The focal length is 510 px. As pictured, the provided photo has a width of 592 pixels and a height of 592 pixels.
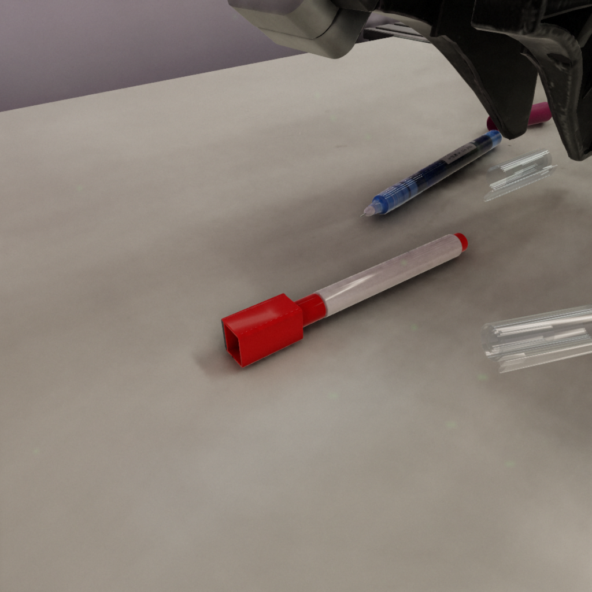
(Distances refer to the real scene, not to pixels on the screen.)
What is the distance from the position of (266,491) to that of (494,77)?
20.8cm

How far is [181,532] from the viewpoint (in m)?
0.119

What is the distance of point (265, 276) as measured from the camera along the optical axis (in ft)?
0.666

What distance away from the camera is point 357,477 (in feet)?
0.422

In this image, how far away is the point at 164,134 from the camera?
34.8 cm

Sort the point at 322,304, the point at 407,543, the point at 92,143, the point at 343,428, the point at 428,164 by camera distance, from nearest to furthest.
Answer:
the point at 407,543
the point at 343,428
the point at 322,304
the point at 428,164
the point at 92,143

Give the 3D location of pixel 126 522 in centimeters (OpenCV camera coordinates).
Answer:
(-4.0, 5.4, 12.2)

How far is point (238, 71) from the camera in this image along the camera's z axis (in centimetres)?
48.3

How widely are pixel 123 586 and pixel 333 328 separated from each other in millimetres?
97

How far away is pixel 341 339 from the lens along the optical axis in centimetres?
17.1

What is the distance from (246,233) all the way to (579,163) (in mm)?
186

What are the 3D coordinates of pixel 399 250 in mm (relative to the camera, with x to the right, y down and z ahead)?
(43, -19, 214)

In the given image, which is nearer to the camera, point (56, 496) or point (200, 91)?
point (56, 496)

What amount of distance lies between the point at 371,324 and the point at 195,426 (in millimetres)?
69

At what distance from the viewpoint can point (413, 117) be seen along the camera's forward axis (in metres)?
0.350

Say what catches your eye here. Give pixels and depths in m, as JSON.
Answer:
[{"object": "blue pen", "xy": [446, 164], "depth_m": 0.261}, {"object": "red pen cap", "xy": [285, 316], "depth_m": 0.161}, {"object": "white pen", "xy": [354, 287], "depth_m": 0.177}]

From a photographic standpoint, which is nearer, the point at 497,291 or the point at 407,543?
the point at 407,543

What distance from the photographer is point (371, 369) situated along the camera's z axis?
159 mm
